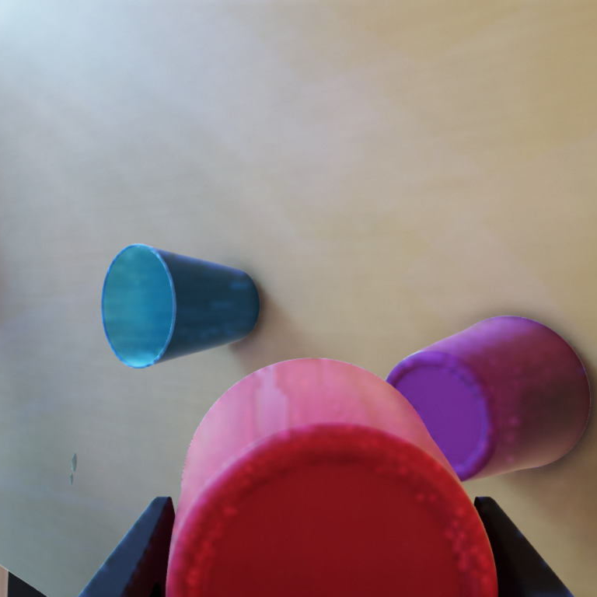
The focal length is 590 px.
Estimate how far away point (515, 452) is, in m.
0.23
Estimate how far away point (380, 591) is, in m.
0.09
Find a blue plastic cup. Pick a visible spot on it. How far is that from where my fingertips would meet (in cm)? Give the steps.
Where the fingertips would meet: pixel (323, 514), depth ≈ 12.1 cm
Blue plastic cup: pixel (213, 313), depth ≈ 36.4 cm
Ahead = object depth - fingertip depth = 36.4 - 12.1 = 24.3 cm
Right of the fingertips ≈ -6.5 cm
Down from the fingertips ≈ -3.5 cm
Total distance = √(ahead² + right² + down²) = √(24.3² + (-6.5)² + (-3.5)²) = 25.4 cm
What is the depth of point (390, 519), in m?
0.09
